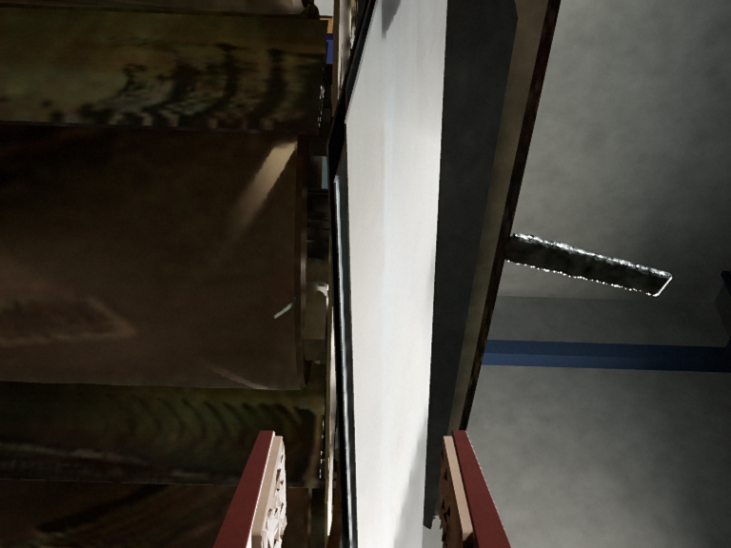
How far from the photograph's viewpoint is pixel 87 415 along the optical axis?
52.6cm

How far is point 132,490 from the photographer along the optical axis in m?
0.564

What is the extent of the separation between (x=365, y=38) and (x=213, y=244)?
236mm

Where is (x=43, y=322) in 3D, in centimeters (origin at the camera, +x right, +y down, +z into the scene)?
(-16.8, 2.5, 41.3)

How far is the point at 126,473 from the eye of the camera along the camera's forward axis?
0.500 meters

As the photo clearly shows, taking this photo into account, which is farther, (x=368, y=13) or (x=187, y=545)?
(x=187, y=545)

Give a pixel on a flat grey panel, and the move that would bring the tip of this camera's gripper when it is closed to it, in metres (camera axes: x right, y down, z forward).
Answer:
(374, 148), offset (0.003, -0.077, -0.009)

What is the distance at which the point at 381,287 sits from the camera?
0.682 feet

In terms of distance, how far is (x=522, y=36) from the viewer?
0.375 m

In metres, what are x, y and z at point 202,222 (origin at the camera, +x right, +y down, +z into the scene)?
(-0.080, -0.026, 0.389)

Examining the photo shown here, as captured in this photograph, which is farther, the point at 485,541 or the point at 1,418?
the point at 1,418

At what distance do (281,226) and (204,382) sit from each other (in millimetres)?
127

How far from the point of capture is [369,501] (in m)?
0.242

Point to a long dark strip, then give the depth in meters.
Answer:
(543, 248), 0.555 meters

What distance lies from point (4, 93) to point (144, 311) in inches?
5.07

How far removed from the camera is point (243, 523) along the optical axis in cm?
15.0

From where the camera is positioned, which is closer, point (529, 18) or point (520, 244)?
point (529, 18)

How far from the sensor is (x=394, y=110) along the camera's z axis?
18.9cm

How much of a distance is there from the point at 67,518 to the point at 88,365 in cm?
18.7
